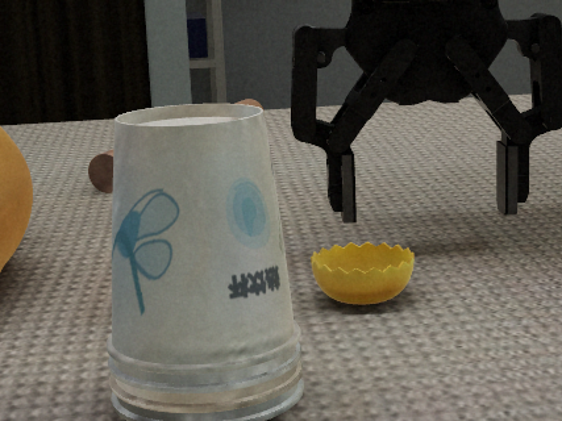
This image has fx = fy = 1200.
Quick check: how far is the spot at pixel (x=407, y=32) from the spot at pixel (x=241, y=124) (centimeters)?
22.3 centimeters.
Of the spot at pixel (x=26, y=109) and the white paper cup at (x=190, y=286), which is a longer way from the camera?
The spot at pixel (x=26, y=109).
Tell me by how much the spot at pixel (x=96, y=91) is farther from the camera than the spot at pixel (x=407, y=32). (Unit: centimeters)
112.1 centimeters.
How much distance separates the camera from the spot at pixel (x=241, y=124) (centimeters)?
41.3 centimeters.
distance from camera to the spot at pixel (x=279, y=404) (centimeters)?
43.3 centimeters.
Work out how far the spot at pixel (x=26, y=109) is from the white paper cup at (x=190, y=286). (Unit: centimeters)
129.1 centimeters.
